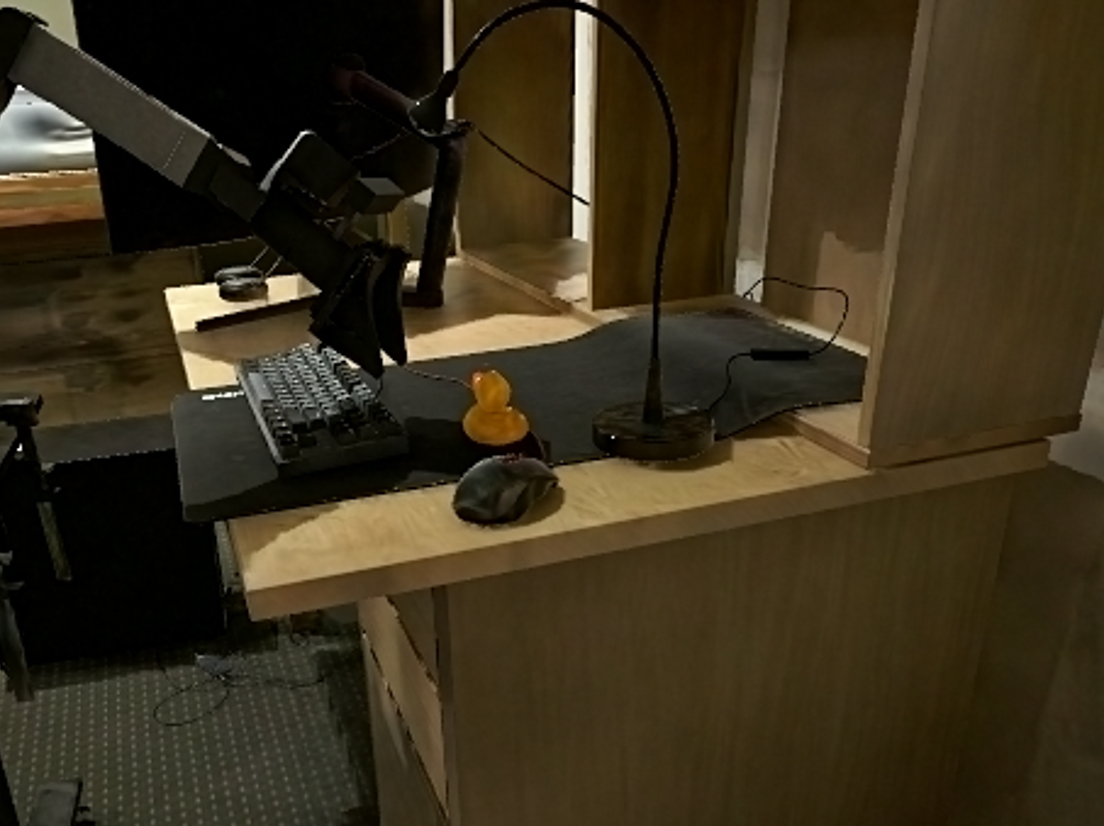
(1) Hey, how wide's the black computer mouse at x=486, y=505?
Solution: 62 mm
